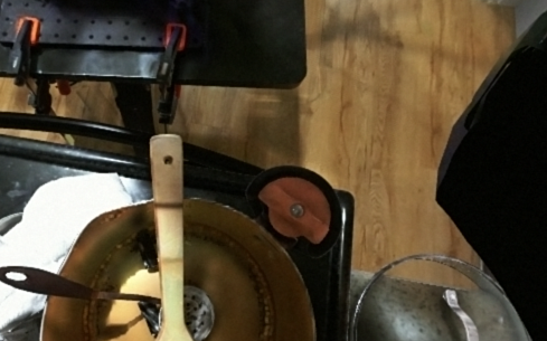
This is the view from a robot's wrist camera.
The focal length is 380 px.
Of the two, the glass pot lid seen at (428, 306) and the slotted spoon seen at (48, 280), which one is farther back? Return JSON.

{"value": "glass pot lid"}

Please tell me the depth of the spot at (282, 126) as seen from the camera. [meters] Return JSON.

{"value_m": 1.53}

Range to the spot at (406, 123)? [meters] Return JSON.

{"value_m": 1.67}

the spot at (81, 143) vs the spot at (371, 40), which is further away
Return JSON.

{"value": "spot at (371, 40)"}

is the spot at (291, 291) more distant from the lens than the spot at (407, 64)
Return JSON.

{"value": false}

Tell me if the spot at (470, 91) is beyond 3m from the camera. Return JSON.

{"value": false}

